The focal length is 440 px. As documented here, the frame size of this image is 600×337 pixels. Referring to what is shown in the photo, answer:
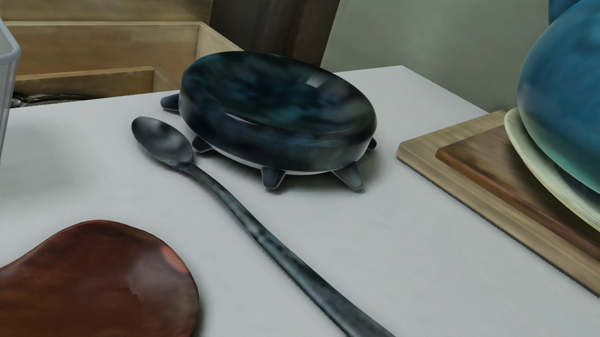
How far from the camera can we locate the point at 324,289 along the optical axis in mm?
201

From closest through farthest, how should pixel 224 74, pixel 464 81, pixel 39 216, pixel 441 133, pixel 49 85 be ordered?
1. pixel 39 216
2. pixel 224 74
3. pixel 441 133
4. pixel 464 81
5. pixel 49 85

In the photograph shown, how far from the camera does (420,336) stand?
0.653 feet

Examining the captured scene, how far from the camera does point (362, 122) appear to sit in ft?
0.926

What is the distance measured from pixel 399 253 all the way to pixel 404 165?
100mm

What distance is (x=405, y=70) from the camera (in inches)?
20.59

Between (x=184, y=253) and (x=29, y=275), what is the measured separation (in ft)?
0.201

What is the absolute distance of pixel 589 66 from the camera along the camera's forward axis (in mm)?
251

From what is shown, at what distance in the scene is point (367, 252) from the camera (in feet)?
0.779

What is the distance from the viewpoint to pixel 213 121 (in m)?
0.247

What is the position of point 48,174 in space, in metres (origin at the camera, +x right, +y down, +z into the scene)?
(-0.126, 0.003, 0.223)

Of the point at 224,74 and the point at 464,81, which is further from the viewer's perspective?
the point at 464,81

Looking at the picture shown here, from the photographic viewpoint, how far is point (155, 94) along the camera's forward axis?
31.9 centimetres

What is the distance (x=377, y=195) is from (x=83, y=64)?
546 mm

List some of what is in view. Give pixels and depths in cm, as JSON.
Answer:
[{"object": "dark teal dish", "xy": [303, 130], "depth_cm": 27.4}, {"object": "long dark spoon", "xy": [166, 144], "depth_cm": 26.5}, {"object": "wooden board", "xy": [549, 243], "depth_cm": 26.8}]

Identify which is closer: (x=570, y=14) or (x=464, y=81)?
(x=570, y=14)

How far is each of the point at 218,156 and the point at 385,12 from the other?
35.5 centimetres

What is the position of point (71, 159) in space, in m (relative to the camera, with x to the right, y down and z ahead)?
(-0.122, -0.005, 0.237)
